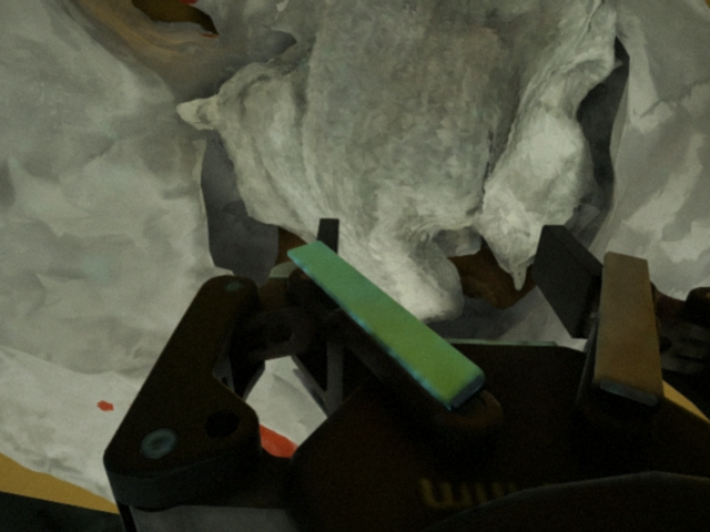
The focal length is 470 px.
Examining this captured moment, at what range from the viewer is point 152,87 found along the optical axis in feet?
0.613

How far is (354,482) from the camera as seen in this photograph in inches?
2.80

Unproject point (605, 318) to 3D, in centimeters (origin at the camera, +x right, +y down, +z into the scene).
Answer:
(5.0, 1.0, 9.3)

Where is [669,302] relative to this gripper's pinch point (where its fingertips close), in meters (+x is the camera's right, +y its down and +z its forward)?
(0.054, 0.020, -0.049)

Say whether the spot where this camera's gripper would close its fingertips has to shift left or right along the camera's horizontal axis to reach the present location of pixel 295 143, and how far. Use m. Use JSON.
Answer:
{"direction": "left", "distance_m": 0.054}

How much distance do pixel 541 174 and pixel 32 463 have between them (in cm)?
30.8

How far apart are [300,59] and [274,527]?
180mm

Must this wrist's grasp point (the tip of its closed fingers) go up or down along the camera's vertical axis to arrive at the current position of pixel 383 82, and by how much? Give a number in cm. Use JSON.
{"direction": "up", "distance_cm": 5.9}

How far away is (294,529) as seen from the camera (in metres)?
0.070

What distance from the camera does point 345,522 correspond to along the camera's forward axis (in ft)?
0.215

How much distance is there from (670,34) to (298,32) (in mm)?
155

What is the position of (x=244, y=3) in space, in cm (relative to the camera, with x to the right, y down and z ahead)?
(-5.1, -12.0, 21.5)

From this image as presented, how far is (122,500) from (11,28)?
0.179 meters

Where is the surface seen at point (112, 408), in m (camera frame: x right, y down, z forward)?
(-0.117, 0.069, 0.226)

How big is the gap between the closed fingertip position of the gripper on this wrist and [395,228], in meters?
0.017

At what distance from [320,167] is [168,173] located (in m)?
0.064

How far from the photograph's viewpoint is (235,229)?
12.05 inches

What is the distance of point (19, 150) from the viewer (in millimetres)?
179

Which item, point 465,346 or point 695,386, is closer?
point 465,346

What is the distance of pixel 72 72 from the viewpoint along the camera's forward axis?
178 mm

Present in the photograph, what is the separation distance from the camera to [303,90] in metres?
0.185

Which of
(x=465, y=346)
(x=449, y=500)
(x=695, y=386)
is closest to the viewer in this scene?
(x=449, y=500)

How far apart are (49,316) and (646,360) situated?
195 mm

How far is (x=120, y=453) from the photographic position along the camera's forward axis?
72 mm

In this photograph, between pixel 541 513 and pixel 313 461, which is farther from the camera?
pixel 313 461

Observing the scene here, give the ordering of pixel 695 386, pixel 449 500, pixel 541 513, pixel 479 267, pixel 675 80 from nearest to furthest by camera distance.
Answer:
1. pixel 541 513
2. pixel 449 500
3. pixel 695 386
4. pixel 675 80
5. pixel 479 267

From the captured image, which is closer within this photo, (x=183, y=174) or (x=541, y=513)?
(x=541, y=513)
